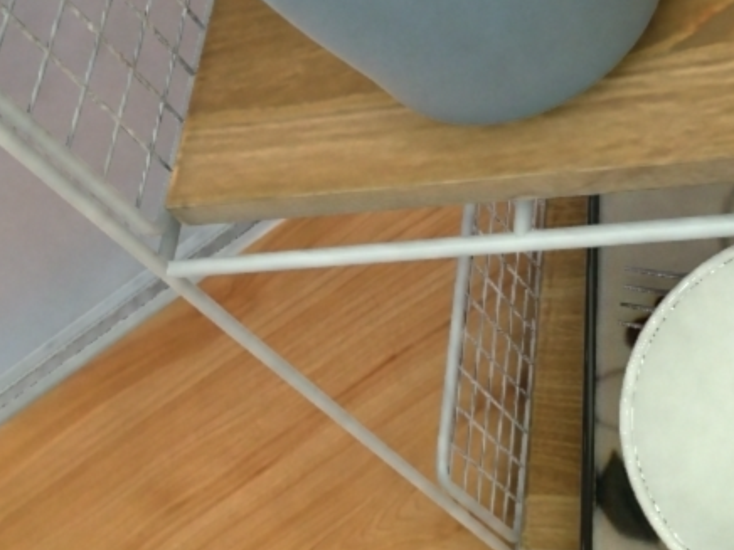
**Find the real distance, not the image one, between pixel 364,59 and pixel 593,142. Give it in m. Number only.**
0.043

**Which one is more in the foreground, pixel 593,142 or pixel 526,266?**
pixel 593,142

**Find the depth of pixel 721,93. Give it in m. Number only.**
0.208

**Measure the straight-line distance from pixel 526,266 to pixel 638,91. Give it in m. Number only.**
0.289

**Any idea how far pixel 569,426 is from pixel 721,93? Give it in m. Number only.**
0.259

